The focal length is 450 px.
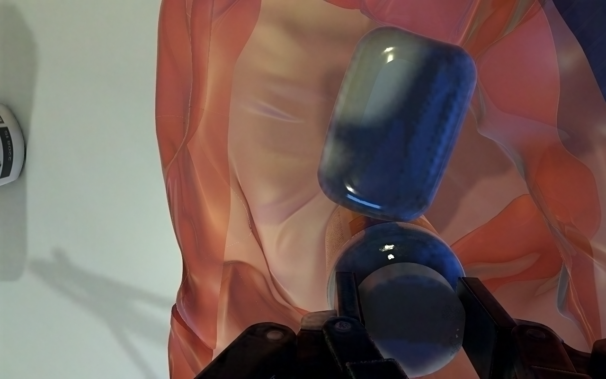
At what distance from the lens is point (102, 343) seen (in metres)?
0.27

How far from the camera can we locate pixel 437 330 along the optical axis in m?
0.15

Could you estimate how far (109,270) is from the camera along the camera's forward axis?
0.855 ft

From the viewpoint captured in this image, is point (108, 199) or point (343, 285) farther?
point (108, 199)

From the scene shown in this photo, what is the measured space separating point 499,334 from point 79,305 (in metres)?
0.24

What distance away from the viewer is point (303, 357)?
115 mm

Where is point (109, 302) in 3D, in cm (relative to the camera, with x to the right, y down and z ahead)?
(-11.5, 6.7, 26.5)

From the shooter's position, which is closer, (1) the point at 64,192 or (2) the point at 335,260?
(2) the point at 335,260

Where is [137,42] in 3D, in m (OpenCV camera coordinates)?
(-0.087, -0.076, 0.233)

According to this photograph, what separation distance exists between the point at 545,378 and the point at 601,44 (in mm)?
200

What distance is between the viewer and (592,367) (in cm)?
11.4

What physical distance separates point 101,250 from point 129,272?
0.02 m

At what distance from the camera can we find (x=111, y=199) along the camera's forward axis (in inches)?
9.90

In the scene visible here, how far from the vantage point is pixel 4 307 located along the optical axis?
0.27 metres

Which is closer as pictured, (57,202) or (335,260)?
(335,260)

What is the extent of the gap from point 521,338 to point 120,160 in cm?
21.2

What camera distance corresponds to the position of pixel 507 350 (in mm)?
124
